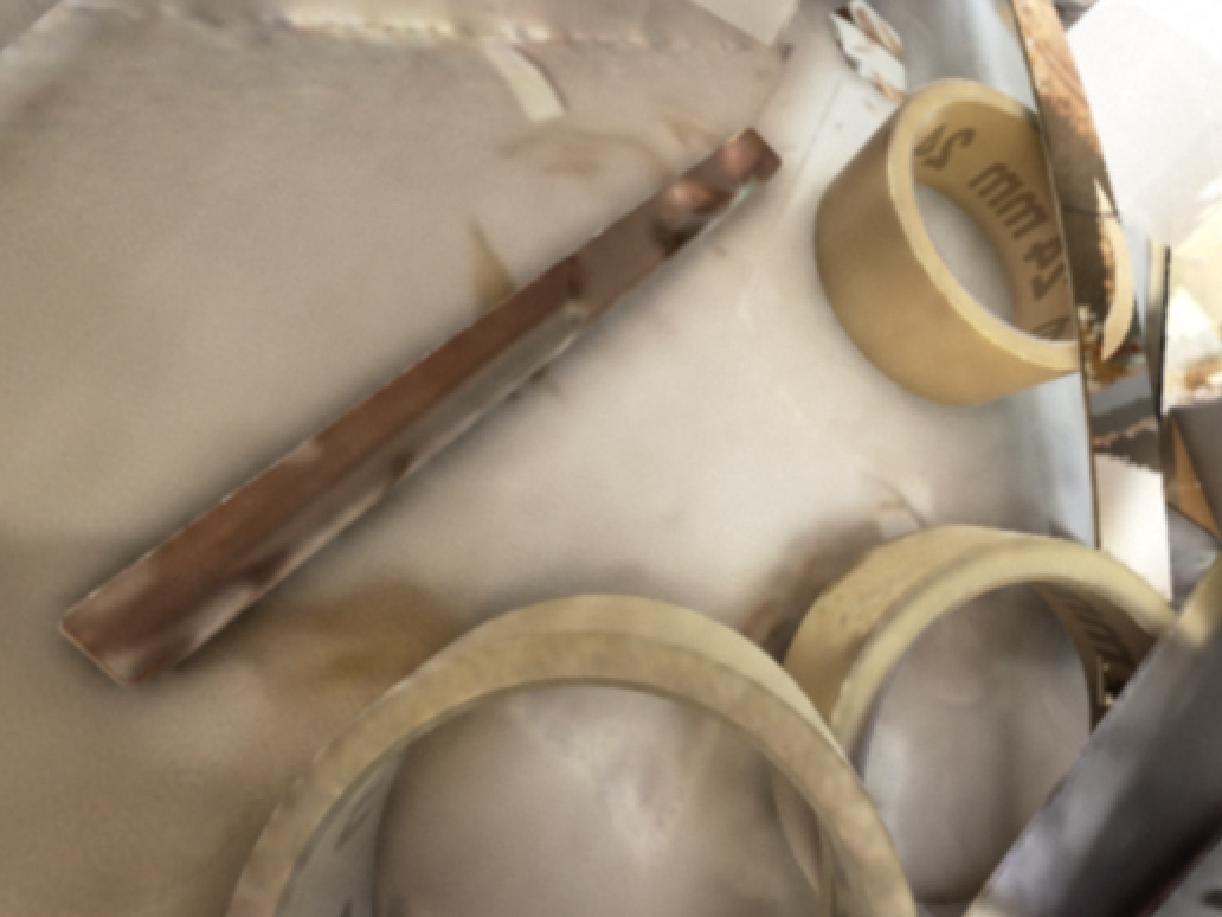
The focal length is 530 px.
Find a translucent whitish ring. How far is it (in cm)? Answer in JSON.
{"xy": [1166, 86], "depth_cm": 23.0}
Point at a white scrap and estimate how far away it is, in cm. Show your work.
Location: (872, 53)
Edge pixels: (833, 10), (904, 81)
Span in the image = √((904 − 833)² + (81 − 10)²) = 100 px
Physical span ≈ 4.1 cm
Depth = focal length × physical span ÷ span in the image = 530 × 4.1 ÷ 100 = 21.7 cm
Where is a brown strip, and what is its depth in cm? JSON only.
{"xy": [230, 553], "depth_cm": 9.7}
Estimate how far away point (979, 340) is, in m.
0.147
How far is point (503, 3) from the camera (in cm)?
16.5
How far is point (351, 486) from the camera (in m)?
0.107
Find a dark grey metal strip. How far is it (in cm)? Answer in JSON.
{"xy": [1083, 892], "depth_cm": 10.4}
